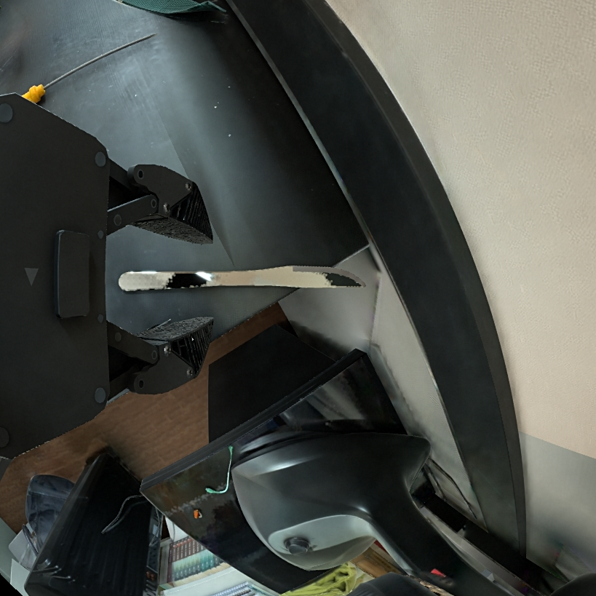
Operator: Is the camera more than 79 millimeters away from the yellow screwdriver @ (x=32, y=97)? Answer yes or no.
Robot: Yes
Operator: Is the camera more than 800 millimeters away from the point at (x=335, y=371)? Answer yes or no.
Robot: No
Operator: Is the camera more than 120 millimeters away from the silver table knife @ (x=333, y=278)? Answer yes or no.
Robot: Yes
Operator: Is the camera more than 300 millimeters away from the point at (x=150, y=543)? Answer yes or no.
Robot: Yes
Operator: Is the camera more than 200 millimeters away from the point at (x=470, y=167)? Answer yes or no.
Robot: No
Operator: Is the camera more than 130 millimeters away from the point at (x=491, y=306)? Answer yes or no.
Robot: Yes
